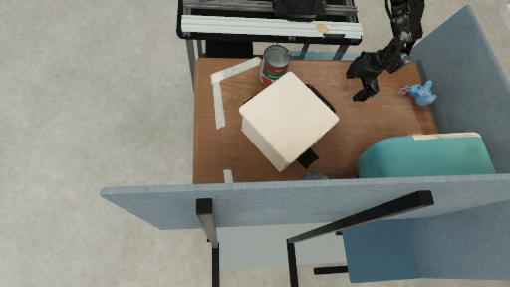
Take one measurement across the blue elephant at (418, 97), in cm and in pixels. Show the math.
Physical span ≈ 5.3 cm
Edges: (415, 84), (420, 105)
Span in pixels = √((420 − 415)² + (105 − 84)²) = 22 px
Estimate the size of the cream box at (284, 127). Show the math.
Physical span ≈ 16.7 cm
Edges: (259, 150), (317, 97)
Span in pixels = √((317 − 259)² + (150 − 97)²) = 79 px
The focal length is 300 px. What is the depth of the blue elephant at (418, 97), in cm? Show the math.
Depth = focal length × physical span ÷ span in pixels = 300 × 5.3 ÷ 22 = 72.3 cm
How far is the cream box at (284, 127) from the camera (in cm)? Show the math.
Depth = focal length × physical span ÷ span in pixels = 300 × 16.7 ÷ 79 = 63.4 cm
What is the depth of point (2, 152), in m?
1.25
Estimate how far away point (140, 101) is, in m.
1.41
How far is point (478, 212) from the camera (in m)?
0.67
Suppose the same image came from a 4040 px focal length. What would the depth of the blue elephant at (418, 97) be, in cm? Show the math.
Depth = focal length × physical span ÷ span in pixels = 4040 × 5.3 ÷ 22 = 973.3 cm
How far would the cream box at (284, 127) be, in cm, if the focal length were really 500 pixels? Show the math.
Depth = focal length × physical span ÷ span in pixels = 500 × 16.7 ÷ 79 = 105.7 cm
